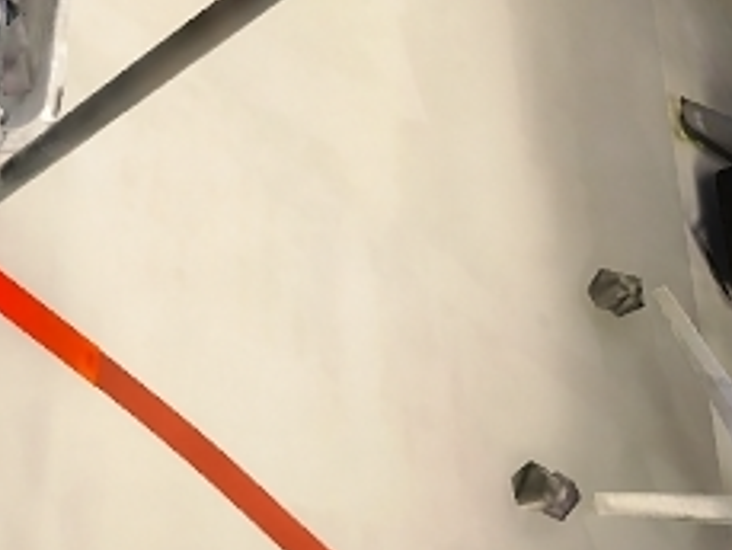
Between the surface at (23, 215) and the surface at (493, 203), the one more in the foreground is the surface at (23, 215).
As far as I can tell, the surface at (132, 375) is 1.5 m from the camera.
The picture puts the surface at (295, 417) at a depth of 1.7 m.
Measured from the camera, the surface at (100, 497) is 1.4 m away.
The segment joining the surface at (493, 203) and the surface at (295, 417) has a length of 0.5 m.
In this photo, of the surface at (660, 71) and the surface at (522, 327), the one closer to the camera is the surface at (522, 327).
The surface at (132, 375) and the surface at (660, 71) are 1.3 m apart.
